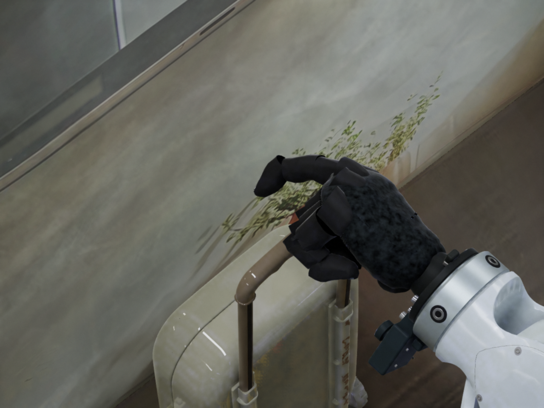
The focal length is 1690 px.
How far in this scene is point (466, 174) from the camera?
72.96 inches

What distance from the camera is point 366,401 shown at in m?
1.671

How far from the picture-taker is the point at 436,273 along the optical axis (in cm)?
119.9

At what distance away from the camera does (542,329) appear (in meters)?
1.179

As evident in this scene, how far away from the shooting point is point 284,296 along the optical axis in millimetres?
1438

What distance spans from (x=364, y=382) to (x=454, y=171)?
0.282 m

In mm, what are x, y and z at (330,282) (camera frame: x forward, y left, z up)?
(1455, -50, -68)

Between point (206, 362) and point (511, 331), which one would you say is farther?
point (206, 362)

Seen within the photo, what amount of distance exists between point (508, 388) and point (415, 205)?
69.5cm

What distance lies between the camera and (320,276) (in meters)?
1.229

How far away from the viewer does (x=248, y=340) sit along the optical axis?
1350 mm

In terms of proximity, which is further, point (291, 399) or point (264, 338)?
point (291, 399)

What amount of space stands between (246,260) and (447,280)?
1.021ft

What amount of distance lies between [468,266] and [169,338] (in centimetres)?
34.4

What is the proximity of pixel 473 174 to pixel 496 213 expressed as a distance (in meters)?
0.056

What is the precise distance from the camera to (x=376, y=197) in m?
1.214

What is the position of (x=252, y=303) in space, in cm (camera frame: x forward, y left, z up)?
(130.6, 1.5, -7.7)

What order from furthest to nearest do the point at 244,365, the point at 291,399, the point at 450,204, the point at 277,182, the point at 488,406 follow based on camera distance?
the point at 450,204 > the point at 291,399 > the point at 244,365 > the point at 277,182 > the point at 488,406

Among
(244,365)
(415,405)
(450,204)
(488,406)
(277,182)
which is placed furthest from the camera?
(450,204)

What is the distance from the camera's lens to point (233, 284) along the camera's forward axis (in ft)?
4.740

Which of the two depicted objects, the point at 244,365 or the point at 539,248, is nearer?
the point at 244,365

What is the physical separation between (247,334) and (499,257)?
52.3 cm

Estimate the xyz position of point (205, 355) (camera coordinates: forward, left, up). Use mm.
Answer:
(1415, 56, -127)
